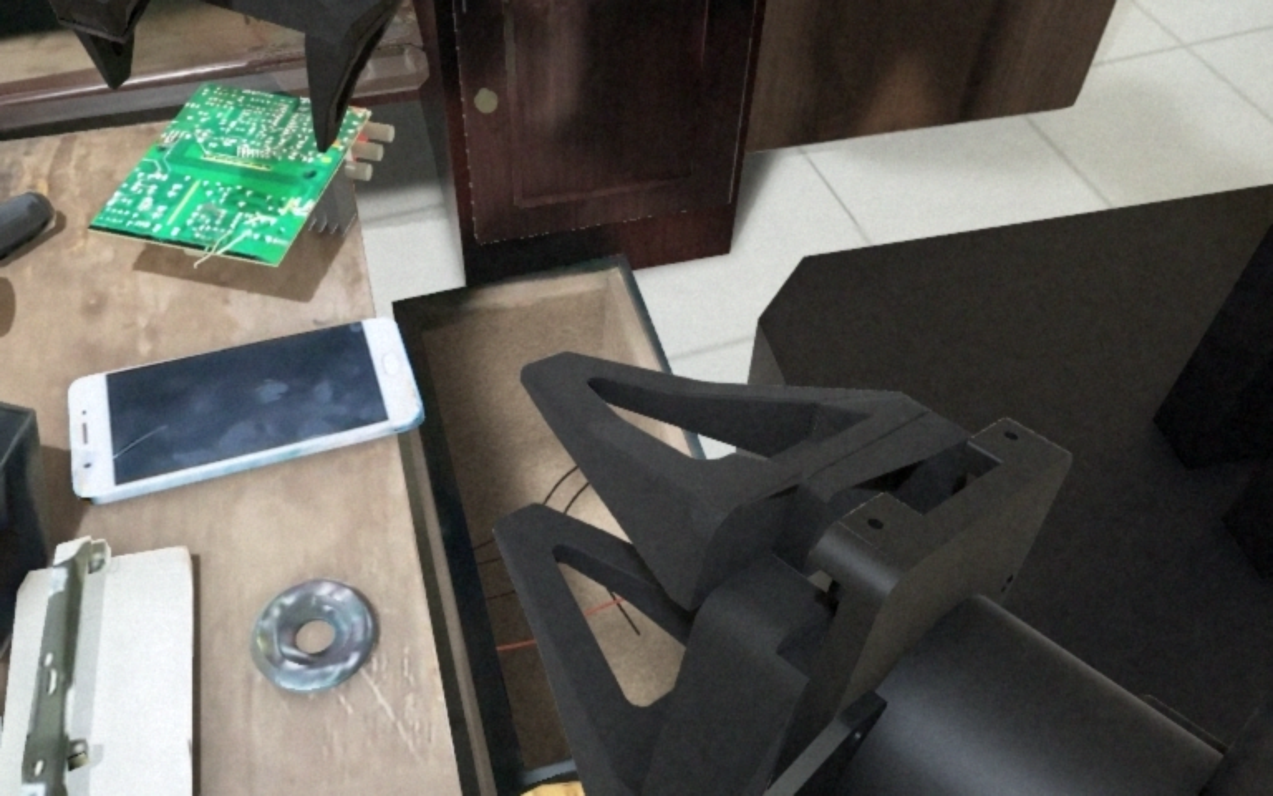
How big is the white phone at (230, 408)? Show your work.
Physical span: about 14.6 cm
Opposite edges: (71, 445), (410, 367)
Span in the image = sqrt((410 - 71)^2 + (445 - 367)^2) = 348 px
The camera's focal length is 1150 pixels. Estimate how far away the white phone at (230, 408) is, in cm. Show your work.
Distance = focal length * physical span / span in the image = 1150 * 14.6 / 348 = 48.2 cm
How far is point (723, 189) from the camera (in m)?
1.237
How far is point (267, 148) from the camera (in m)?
0.573
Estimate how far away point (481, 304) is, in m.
0.968
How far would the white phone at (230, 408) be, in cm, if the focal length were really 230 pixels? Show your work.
Distance = focal length * physical span / span in the image = 230 * 14.6 / 348 = 9.6 cm
